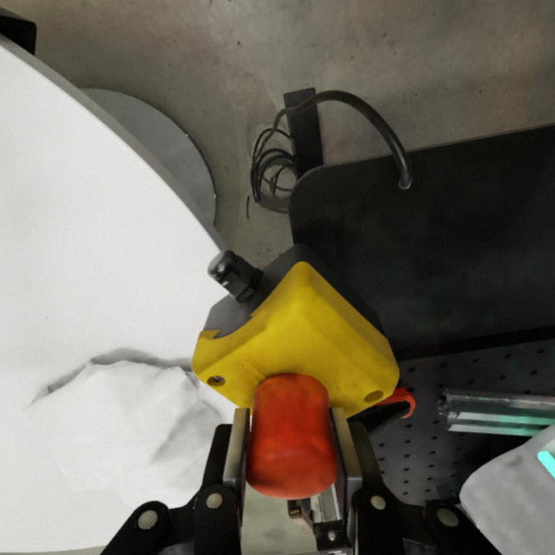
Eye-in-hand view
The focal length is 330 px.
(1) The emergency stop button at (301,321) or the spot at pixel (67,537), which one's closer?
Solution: emergency stop button at (301,321)
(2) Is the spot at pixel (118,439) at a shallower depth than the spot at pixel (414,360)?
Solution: no
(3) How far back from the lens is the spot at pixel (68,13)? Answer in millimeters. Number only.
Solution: 743
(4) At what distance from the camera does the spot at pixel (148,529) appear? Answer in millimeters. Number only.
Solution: 96
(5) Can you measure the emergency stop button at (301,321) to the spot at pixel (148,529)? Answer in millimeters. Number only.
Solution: 81
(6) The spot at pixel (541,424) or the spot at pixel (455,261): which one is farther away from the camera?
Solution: spot at pixel (541,424)
